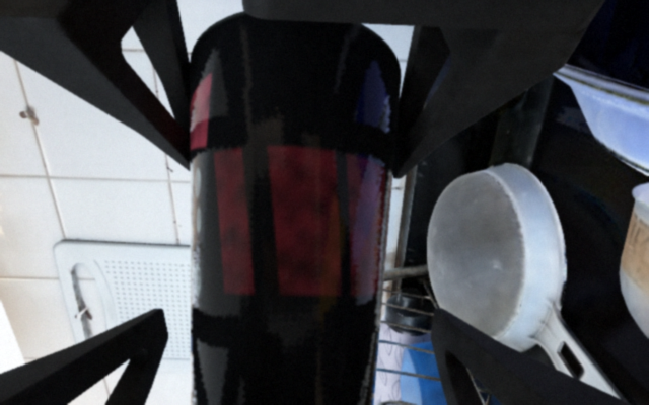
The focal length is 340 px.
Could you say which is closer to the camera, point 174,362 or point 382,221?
point 382,221

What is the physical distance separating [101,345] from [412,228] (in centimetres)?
38.8

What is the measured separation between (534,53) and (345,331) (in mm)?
82

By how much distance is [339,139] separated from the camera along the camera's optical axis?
10.2 cm

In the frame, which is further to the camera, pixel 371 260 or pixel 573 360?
pixel 573 360

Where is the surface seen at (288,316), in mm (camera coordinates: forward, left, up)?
(92, 10, -31)

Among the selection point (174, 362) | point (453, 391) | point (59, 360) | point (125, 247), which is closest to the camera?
point (59, 360)

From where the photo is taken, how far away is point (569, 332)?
241 mm

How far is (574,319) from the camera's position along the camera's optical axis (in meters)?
0.247

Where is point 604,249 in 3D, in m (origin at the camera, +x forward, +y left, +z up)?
(0.287, -0.234, -0.039)

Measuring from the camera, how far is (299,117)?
100 mm

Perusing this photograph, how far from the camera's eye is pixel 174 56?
0.122 metres

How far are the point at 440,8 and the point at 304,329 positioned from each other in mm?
81

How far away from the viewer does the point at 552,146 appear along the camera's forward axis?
0.285m

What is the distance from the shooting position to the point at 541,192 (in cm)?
27.6

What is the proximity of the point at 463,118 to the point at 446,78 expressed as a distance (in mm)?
12

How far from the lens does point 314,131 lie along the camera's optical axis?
3.94 inches
